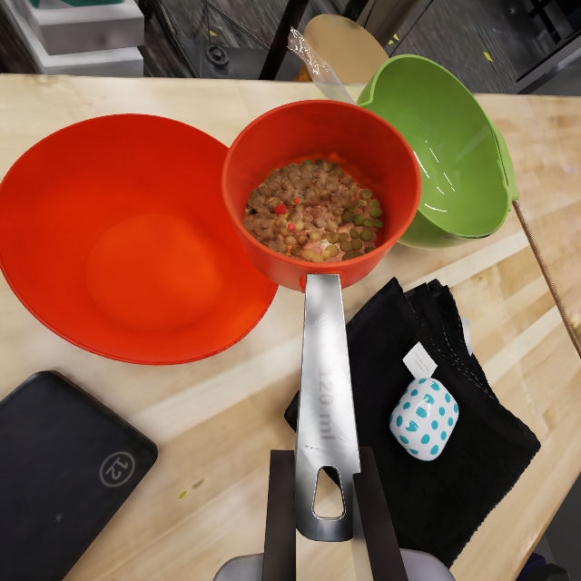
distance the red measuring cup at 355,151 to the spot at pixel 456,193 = 11.1 inches
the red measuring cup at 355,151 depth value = 5.3 inches
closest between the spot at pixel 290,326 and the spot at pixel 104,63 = the spot at pixel 290,326
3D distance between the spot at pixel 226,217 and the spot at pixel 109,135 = 3.5 inches
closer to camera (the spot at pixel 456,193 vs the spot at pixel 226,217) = the spot at pixel 226,217
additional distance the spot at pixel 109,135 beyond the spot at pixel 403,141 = 2.1 inches
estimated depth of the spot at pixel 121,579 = 7.2 inches
